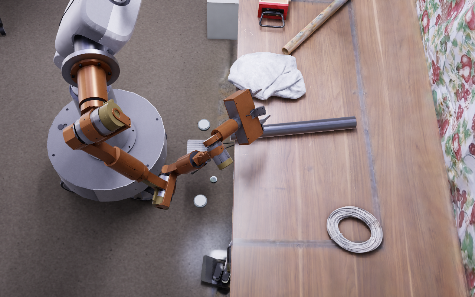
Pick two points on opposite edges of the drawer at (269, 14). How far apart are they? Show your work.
True size ≈ 11.5 cm
Edges: (258, 14), (286, 14)
Size in the image = 286 - 258 = 28 px
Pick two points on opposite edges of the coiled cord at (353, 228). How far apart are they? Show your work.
True size ≈ 17.9 cm
Edges: (330, 213), (378, 245)
Size in the image = √((378 - 330)² + (245 - 213)²) = 58 px
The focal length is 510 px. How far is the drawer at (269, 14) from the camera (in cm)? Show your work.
Distance from the camera = focal length · true size / size in the image = 510 · 11.5 / 28 = 209.5 cm
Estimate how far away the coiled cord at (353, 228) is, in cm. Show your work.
Distance from the camera = focal length · true size / size in the image = 510 · 17.9 / 58 = 157.4 cm
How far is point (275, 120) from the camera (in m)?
1.840
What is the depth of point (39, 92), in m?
2.873
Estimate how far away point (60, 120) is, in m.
2.417
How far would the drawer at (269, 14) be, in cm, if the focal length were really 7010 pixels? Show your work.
Distance from the camera = focal length · true size / size in the image = 7010 · 11.5 / 28 = 2879.1 cm
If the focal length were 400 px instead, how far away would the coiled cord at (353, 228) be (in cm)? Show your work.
Distance from the camera = focal length · true size / size in the image = 400 · 17.9 / 58 = 123.4 cm
